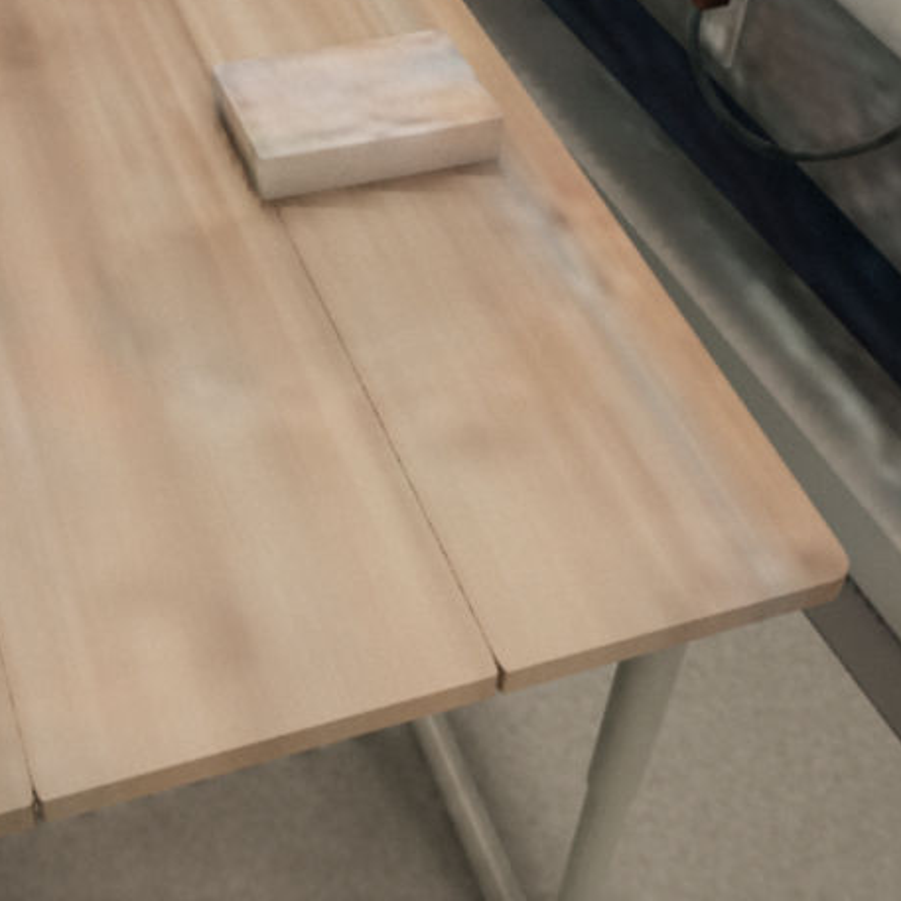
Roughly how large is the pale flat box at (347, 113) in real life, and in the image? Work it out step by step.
Actual size ~ 11.8 cm
Edge pixels: (227, 134), (486, 91)
Size in the image = sqrt((486 - 227)**2 + (134 - 91)**2) = 263 px
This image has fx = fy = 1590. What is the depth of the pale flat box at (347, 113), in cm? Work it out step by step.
Depth = focal length * actual size / size in the image = 1590 * 11.8 / 263 = 71.3 cm
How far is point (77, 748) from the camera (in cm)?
49.8
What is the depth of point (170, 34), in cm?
77.3
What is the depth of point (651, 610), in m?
0.552
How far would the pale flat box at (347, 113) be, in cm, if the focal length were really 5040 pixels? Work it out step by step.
Depth = focal length * actual size / size in the image = 5040 * 11.8 / 263 = 226.1 cm
